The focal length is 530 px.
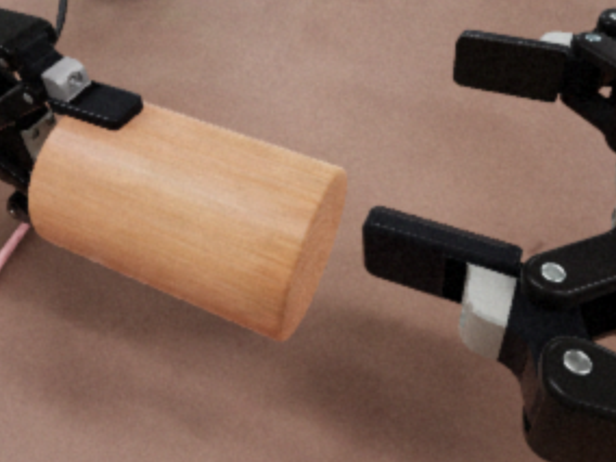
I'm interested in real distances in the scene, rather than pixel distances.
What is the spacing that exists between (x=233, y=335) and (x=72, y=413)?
0.384 ft

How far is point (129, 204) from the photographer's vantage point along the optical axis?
226 millimetres

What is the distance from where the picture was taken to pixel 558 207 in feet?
1.564

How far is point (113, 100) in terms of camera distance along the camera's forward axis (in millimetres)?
237

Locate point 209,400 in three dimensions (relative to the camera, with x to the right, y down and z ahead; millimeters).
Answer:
(-67, 108, 401)

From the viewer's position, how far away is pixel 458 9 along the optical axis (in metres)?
0.695

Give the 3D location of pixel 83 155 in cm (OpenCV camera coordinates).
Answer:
(-9.7, -3.6, 23.1)

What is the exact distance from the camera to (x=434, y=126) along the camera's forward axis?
21.74 inches

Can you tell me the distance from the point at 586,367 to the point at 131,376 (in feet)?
1.198

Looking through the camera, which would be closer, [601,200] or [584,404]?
[584,404]

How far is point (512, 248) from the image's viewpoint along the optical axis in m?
0.125

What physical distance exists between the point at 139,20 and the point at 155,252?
62.6cm

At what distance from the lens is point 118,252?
23.7 cm

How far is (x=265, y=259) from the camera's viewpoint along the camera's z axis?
0.703 ft

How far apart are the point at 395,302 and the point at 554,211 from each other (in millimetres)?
170

